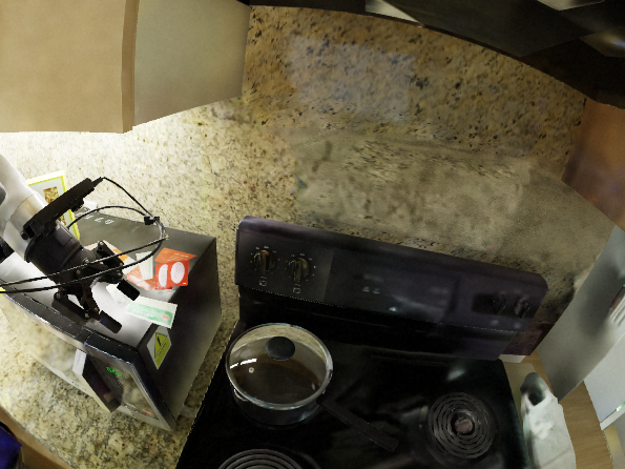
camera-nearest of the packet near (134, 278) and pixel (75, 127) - pixel (75, 127)
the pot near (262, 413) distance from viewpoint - 47.0cm
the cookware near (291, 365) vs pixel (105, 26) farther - the cookware near (291, 365)
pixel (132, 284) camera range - 47.2cm
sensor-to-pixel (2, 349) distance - 49.2cm
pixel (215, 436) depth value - 46.5cm
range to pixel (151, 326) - 40.6cm
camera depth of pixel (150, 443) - 45.9cm
